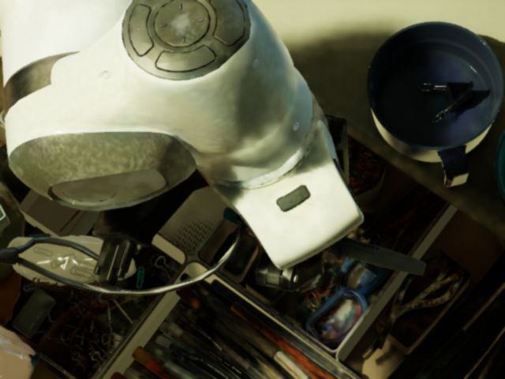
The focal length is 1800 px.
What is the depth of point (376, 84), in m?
1.463
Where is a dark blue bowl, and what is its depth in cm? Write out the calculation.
Location: (420, 136)
Endpoints: (403, 154), (463, 27)
Apparent size = √((463 - 403)² + (154 - 27)²) = 140 px
Actual size ≈ 11.2 cm
Depth = focal length · actual size / apparent size = 1800 · 11.2 / 140 = 144.0 cm
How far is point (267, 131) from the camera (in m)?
1.063
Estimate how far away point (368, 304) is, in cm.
162.1
